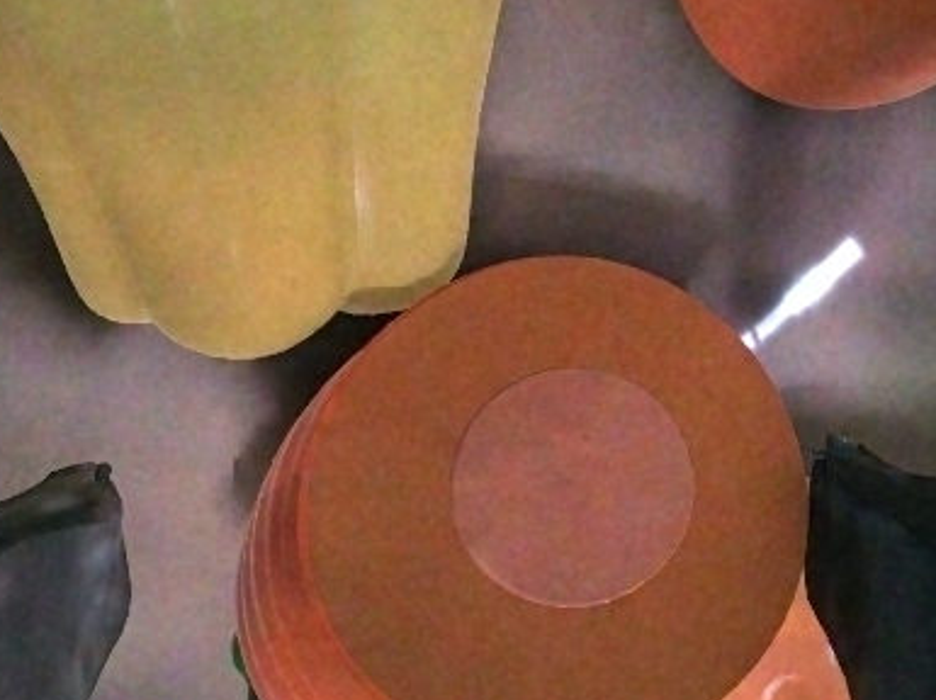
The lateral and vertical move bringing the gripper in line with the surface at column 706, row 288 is 21mm to the right and 8mm up.
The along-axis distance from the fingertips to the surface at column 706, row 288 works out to 16mm.
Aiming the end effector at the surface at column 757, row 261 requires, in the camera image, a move up.
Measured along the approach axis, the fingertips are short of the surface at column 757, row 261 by 16mm.
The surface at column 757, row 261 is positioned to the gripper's right.
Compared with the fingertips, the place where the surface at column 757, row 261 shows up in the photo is higher.
